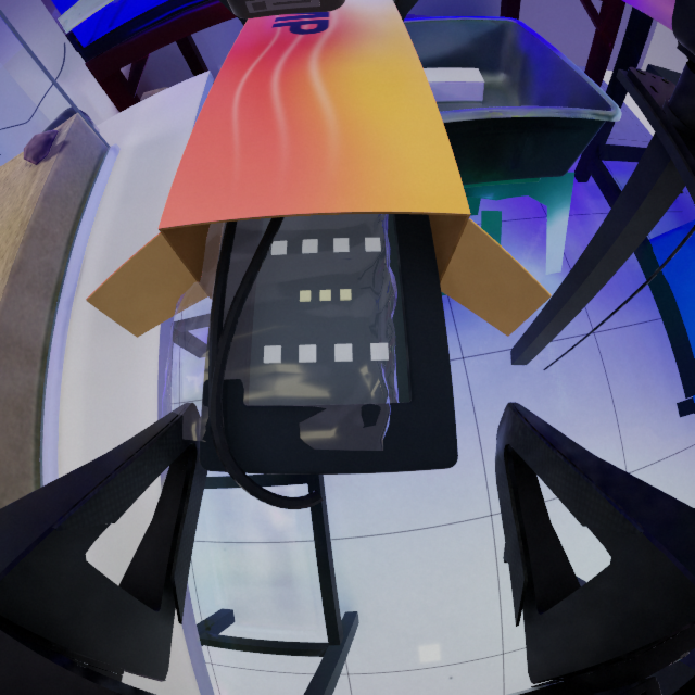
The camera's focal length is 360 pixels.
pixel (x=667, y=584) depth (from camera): 30 millimeters
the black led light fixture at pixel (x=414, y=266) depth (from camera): 104 millimeters
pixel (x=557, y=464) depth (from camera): 66 millimeters
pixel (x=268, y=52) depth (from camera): 105 millimeters
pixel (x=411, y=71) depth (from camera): 99 millimeters
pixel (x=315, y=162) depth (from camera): 82 millimeters
